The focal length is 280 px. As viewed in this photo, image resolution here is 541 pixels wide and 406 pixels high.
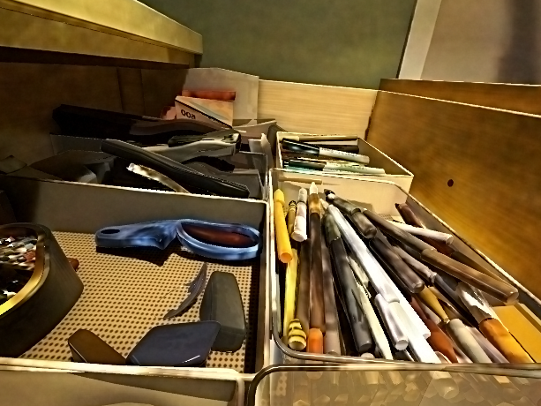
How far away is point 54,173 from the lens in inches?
11.58

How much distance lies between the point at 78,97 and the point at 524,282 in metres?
0.568

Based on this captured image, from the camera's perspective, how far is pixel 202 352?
0.412 feet

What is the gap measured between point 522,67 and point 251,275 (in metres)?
0.732

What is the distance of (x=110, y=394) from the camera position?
0.110 m

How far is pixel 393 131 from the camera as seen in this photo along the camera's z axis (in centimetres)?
45.4

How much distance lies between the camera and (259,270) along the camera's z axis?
0.226m

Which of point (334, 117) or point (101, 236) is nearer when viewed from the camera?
point (101, 236)

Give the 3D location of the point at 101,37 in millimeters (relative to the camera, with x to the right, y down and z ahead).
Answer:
(-152, -149, 260)

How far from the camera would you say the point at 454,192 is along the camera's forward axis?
0.966 ft

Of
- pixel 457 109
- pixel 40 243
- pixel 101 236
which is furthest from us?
pixel 457 109

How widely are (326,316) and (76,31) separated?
11.02 inches

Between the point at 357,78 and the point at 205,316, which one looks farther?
the point at 357,78

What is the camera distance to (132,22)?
0.920 ft

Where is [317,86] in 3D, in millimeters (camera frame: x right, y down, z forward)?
(89, -220, 535)

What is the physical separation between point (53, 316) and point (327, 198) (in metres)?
0.226

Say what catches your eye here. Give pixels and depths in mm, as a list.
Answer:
- black pen (337, 250): 201 mm

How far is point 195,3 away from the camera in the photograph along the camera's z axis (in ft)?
1.746
